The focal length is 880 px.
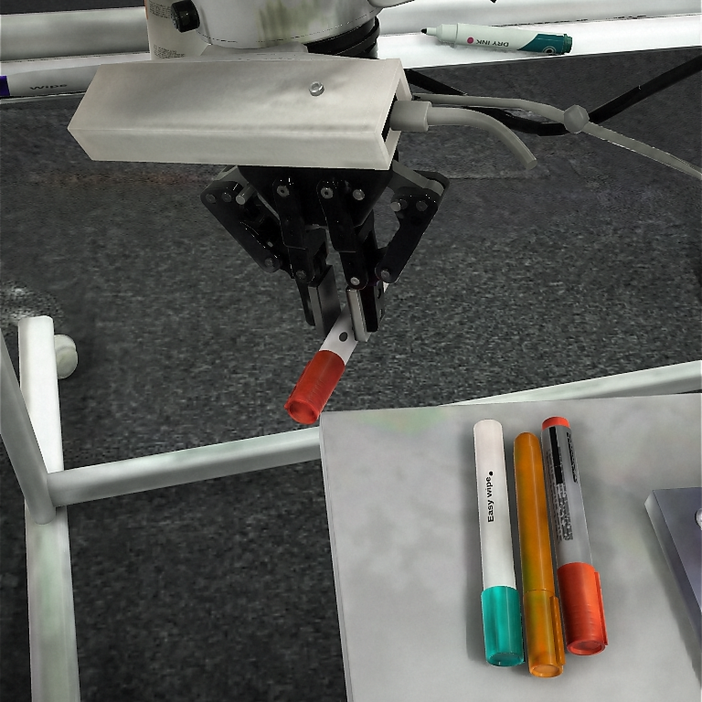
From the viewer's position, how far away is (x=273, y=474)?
4.498 ft

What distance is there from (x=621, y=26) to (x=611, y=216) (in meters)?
1.090

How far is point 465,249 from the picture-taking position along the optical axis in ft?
5.753

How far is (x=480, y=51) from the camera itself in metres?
0.760

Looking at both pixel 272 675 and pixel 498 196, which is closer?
pixel 272 675

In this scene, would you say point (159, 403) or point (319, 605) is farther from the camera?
point (159, 403)

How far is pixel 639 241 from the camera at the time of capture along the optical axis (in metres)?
1.808

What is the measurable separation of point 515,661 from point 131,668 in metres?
0.865

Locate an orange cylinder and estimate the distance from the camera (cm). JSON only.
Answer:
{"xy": [535, 519], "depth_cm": 46.3}

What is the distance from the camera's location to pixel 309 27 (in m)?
0.361

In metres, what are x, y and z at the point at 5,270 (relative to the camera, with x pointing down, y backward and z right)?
(-0.150, -1.622, -0.638)

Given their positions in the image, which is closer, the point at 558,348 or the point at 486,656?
the point at 486,656

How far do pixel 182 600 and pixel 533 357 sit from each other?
74.2 centimetres

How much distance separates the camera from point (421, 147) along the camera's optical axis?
196.8 cm

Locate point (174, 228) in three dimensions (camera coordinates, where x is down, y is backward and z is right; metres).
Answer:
(-0.243, -1.731, -0.349)

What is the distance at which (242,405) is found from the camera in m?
1.456

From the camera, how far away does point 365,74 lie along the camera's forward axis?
32.1cm

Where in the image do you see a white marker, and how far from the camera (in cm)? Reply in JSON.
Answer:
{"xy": [492, 563], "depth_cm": 44.4}

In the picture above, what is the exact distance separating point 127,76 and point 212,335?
1207mm
